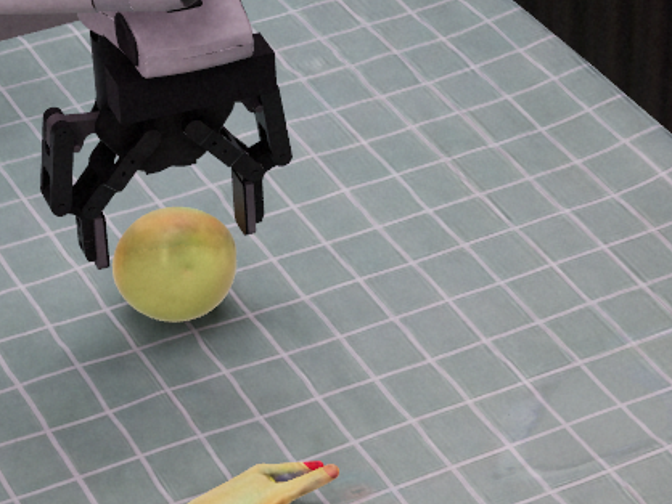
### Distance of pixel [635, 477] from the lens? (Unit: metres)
1.45 m.

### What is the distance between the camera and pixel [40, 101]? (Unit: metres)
1.81 m.

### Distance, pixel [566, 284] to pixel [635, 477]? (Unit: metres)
0.19 m.

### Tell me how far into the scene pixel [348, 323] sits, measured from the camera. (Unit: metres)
1.58 m.

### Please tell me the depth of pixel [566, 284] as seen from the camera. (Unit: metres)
1.61 m.

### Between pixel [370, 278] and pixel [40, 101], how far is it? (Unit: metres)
0.32 m.

